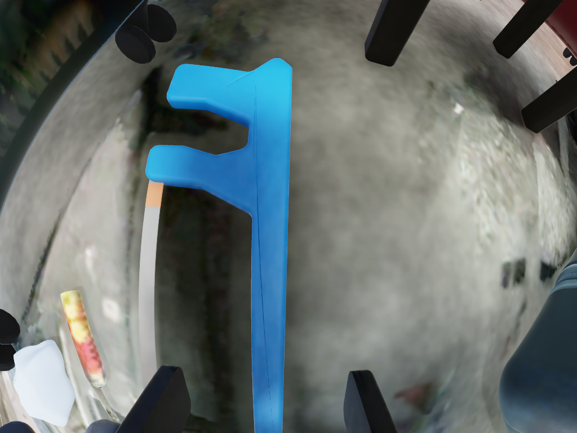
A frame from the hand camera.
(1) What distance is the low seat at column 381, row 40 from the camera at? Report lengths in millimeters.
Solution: 186 millimeters.
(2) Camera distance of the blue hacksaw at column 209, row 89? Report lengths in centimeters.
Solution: 17.9 centimeters.
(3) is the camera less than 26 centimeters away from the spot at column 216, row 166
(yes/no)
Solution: Yes.
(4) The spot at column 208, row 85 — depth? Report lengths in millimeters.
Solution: 180 millimeters.
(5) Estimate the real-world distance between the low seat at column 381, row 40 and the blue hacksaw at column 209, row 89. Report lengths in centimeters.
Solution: 15.7 centimeters.
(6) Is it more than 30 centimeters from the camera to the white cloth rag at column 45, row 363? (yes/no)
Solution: No.
